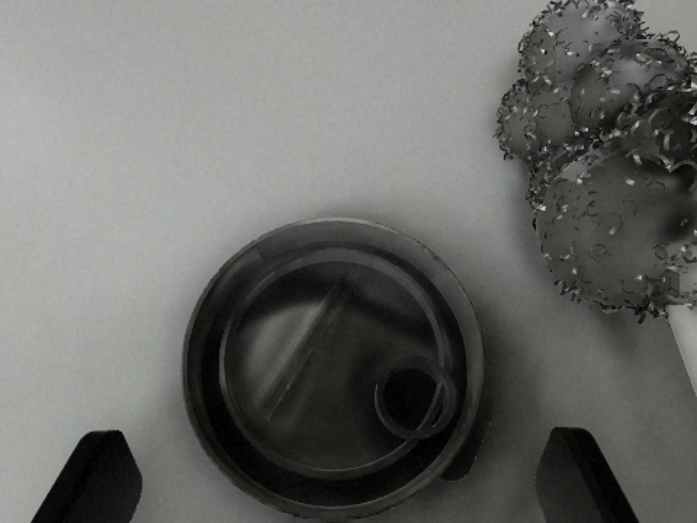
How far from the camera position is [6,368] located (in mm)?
131

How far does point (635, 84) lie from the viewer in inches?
4.64

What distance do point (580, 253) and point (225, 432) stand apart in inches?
4.14

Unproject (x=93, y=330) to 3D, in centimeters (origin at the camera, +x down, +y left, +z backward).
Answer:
(2.2, 8.0, -13.6)

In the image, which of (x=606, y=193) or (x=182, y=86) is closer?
(x=606, y=193)

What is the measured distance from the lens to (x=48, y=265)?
0.146 m

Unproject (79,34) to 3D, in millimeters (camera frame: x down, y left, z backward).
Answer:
(-102, 121, -197)

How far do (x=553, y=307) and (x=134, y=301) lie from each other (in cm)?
13.6

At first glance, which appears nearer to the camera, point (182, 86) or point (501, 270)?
point (501, 270)

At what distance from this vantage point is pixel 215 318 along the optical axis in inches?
5.23

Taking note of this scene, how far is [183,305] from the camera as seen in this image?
0.460 ft

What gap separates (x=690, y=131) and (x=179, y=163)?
157mm

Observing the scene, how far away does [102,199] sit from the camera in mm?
158

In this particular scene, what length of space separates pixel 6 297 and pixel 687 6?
31.6 cm

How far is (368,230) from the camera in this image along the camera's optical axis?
137 millimetres

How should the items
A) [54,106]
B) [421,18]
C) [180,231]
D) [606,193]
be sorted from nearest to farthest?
[606,193] → [180,231] → [54,106] → [421,18]

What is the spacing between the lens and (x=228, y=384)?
0.394ft
